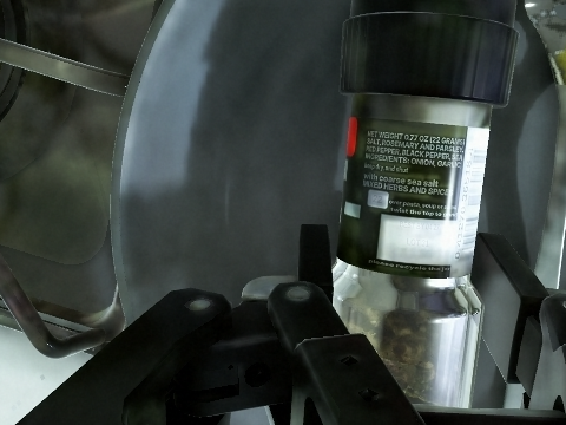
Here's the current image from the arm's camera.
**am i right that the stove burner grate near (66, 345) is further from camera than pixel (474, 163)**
Yes

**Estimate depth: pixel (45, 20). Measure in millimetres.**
257 mm

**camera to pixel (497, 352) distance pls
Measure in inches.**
5.7 in

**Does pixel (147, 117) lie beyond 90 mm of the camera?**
Yes

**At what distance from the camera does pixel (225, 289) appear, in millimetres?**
193 mm

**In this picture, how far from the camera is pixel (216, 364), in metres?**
0.115 m

